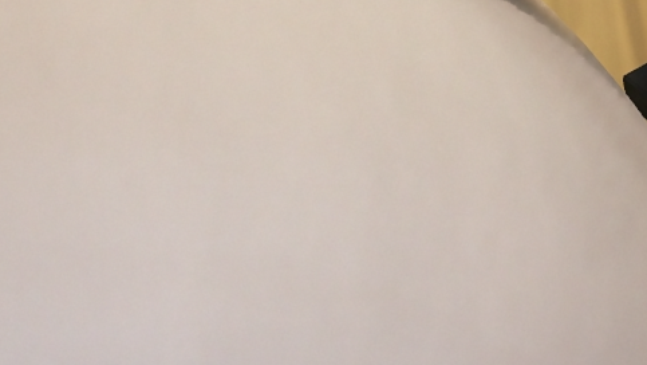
How far into the scene is the surface at (148, 120), counting from the camera? (in inches)
10

depth of the surface at (508, 48)
(in inches)
11

How far back from the lens is the surface at (319, 12)? (in inches)
11

